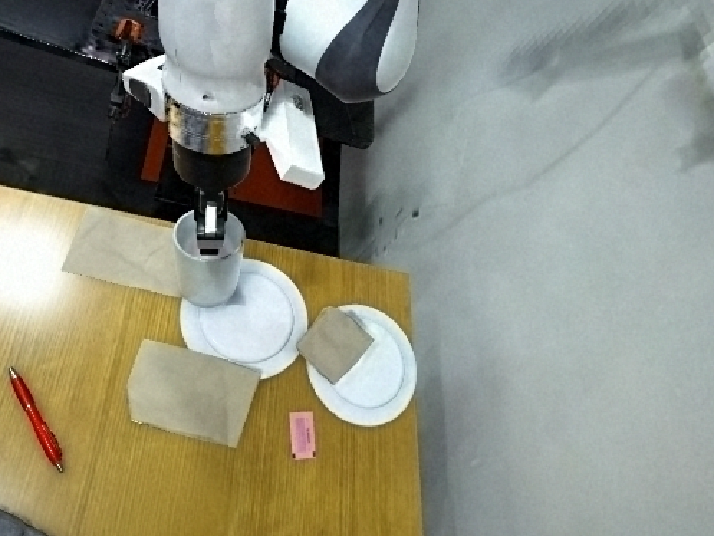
which one closer to camera, the pink packet located at (303, 430) or the spot at (221, 92)? Return JSON.
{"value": "spot at (221, 92)"}
What's the range from the camera to the white round plate located at (267, 318)? Measure in cm. No need to be exact. Return JSON.
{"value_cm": 80}
Between the spot at (414, 440) and the spot at (322, 532), which is further from where the shot was taken? Return JSON.
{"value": "spot at (414, 440)"}
In three-dimensional space, how far apart are the pink packet located at (303, 430) and the beige napkin located at (112, 245)? Measure in cm. No need to be exact. Return JSON.
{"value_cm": 37}
How much distance separates the camera from the beige napkin located at (112, 245)? Measure in cm. No need to be exact. Return JSON.
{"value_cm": 75}
